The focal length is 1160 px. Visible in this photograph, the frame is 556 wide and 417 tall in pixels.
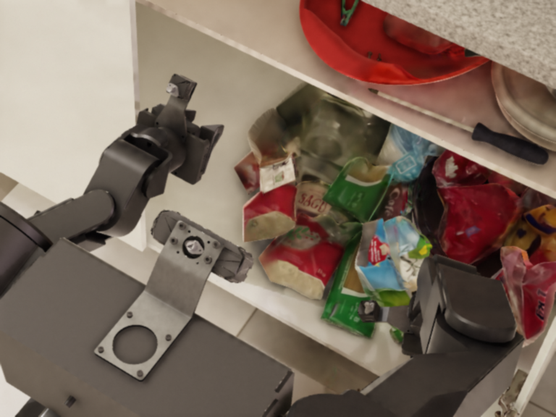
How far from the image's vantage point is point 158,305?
104.5 centimetres

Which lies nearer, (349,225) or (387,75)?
(387,75)

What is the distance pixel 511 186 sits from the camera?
1.949 metres

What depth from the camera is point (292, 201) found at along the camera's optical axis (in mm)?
1846

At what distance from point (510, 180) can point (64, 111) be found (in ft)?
2.472

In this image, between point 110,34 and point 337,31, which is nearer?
point 110,34

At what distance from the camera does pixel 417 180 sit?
6.310 ft

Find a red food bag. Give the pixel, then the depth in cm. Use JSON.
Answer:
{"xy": [314, 266], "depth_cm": 182.8}

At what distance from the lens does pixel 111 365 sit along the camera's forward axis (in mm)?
1011

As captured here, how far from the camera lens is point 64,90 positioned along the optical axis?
1.685m

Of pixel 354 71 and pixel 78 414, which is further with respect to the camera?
pixel 354 71

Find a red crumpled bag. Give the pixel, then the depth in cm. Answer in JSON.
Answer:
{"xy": [481, 231], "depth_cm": 184.2}

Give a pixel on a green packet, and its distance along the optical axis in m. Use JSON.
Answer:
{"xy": [357, 191], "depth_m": 1.863}

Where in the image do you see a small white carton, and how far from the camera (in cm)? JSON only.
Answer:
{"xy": [287, 176], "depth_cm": 186.6}

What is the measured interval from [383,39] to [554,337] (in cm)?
49.9

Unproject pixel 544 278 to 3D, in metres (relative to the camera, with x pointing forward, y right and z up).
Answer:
(1.661, 0.382, -0.100)

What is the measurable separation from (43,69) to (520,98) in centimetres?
67.9

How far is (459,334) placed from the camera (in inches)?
50.77

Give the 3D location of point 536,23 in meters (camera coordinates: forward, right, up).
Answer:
(1.184, 0.265, 0.190)

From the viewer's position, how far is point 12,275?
3.577 ft

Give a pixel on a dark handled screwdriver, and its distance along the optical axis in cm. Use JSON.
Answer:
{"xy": [510, 145], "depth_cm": 154.4}

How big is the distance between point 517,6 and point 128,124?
2.145ft
